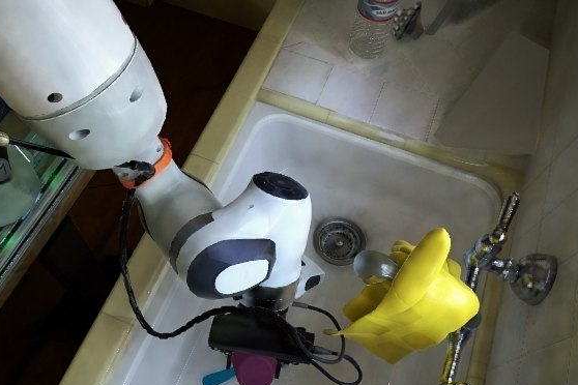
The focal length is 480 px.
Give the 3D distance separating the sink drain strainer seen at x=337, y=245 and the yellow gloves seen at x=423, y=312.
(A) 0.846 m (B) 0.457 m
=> (B)
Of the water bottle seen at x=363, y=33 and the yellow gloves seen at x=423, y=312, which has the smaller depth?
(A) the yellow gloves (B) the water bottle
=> (A)
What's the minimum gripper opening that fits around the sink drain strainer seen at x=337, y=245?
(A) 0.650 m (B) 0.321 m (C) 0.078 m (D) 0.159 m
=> (C)
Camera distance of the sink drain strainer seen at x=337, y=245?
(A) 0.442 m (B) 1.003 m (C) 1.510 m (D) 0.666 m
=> (B)
